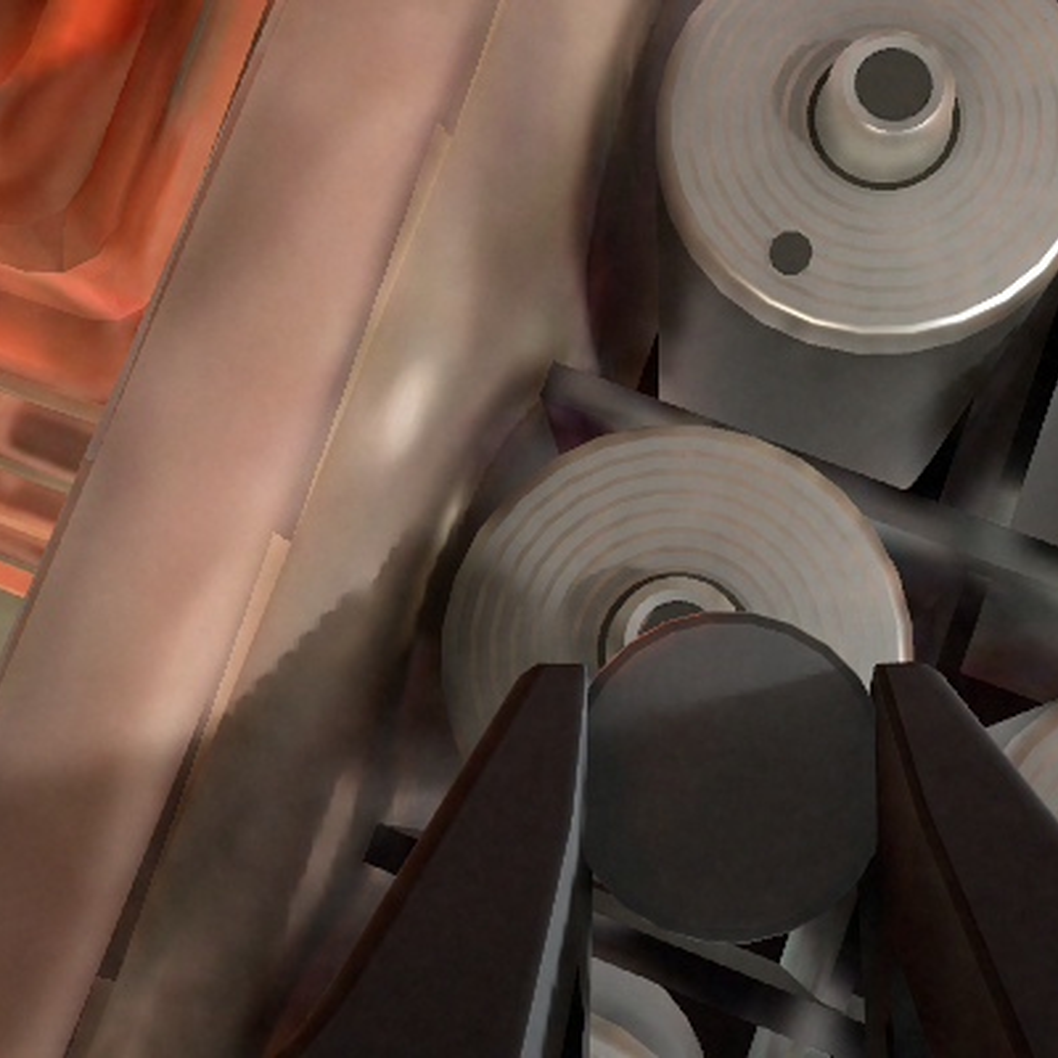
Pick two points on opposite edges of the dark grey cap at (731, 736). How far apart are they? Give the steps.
True size ≈ 1.6 cm
Endpoints: (731, 611), (731, 940)
Size in pixels = 940 − 611 = 329 px
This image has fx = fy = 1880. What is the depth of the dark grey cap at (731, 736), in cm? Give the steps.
Distance from the camera = focal length × true size ÷ size in pixels = 1880 × 1.6 ÷ 329 = 9.1 cm
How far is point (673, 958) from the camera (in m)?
0.145
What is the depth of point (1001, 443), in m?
0.168
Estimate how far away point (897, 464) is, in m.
0.188
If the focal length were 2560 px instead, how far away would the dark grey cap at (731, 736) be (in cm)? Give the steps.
Distance from the camera = focal length × true size ÷ size in pixels = 2560 × 1.6 ÷ 329 = 12.4 cm
